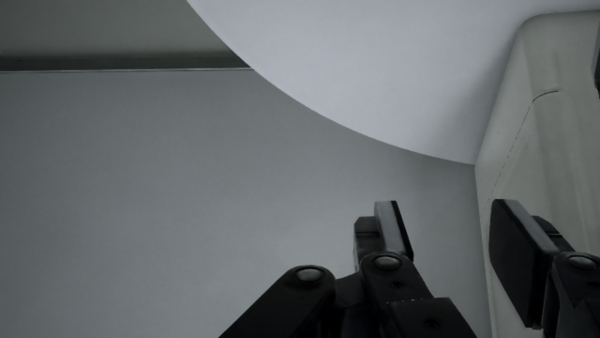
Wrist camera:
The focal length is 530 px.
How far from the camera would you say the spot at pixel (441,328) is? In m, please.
0.090 meters
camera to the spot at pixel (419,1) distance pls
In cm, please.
38.1 centimeters
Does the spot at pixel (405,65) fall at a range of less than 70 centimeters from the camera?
yes
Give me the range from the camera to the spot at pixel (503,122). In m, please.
0.473 meters
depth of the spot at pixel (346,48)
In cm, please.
43.6 centimeters
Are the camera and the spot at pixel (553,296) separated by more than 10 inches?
no
